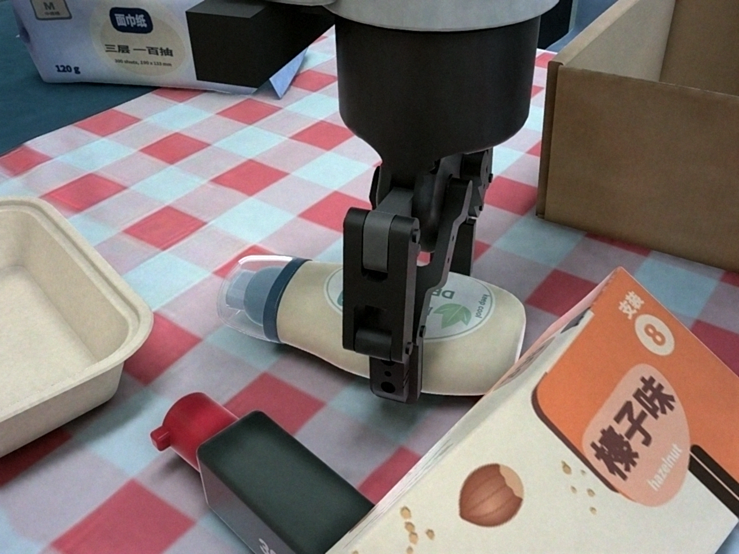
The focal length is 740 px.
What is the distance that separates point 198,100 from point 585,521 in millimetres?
522

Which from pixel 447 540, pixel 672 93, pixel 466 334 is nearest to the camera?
pixel 447 540

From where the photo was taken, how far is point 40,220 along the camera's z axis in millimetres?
419

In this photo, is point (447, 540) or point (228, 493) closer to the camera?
point (447, 540)

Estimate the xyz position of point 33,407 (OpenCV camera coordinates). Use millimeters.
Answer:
(-142, 55, 314)

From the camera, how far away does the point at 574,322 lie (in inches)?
10.52

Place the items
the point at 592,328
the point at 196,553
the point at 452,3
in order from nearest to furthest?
the point at 452,3 < the point at 592,328 < the point at 196,553

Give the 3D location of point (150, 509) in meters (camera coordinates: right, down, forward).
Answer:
(-0.089, 0.095, 0.304)

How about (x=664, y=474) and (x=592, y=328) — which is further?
(x=592, y=328)

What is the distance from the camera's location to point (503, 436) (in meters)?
0.23

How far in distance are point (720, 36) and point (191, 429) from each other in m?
0.52

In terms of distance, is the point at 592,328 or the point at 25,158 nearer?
the point at 592,328

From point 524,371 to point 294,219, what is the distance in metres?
0.26

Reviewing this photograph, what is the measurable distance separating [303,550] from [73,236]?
231 millimetres

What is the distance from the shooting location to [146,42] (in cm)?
63.6

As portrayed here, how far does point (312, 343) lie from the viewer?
0.35 metres

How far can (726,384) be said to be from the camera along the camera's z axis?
275 millimetres

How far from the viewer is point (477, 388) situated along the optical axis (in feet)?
1.09

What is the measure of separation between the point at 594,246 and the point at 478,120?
21.6cm

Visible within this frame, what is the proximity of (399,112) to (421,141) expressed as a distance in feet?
0.04

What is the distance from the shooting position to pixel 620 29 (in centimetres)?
49.1

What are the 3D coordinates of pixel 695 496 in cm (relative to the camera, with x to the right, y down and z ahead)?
(10.6, 7.1, 24.2)

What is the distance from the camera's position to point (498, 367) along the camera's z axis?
0.33 m
